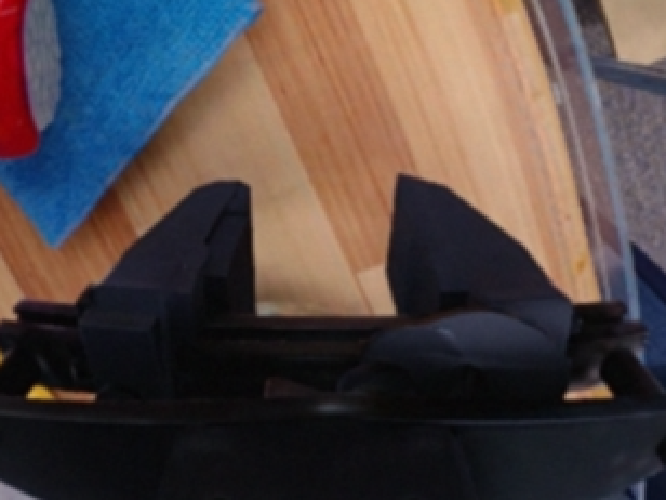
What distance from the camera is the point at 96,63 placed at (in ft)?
0.399

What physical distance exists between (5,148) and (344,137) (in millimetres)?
95

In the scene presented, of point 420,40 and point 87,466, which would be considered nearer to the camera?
point 87,466

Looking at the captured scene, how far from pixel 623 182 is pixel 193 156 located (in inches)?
29.04

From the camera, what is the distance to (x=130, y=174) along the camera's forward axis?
5.77 inches

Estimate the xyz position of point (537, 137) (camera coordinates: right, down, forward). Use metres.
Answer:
(0.061, -0.032, 0.140)

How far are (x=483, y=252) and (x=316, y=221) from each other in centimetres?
8.3

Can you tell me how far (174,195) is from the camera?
5.87 inches

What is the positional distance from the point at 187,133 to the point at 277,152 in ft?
0.090

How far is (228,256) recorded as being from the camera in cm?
7.8

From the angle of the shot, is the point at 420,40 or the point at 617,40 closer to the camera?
the point at 420,40

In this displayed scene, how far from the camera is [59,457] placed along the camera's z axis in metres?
0.051

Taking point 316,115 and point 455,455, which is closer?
point 455,455

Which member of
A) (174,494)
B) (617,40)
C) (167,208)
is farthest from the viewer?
(617,40)

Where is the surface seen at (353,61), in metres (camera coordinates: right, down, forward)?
(0.006, -0.051, 0.132)

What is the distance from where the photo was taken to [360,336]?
73mm

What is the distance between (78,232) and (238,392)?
0.115 m

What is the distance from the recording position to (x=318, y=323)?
0.072 m

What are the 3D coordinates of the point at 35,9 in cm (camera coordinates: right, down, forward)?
(-7.8, -6.0, 10.6)

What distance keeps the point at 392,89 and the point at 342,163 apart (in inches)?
1.00

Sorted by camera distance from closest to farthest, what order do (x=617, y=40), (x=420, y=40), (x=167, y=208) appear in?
(x=420, y=40)
(x=167, y=208)
(x=617, y=40)

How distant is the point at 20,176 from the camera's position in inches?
5.43

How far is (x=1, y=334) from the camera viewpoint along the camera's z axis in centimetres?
6.4
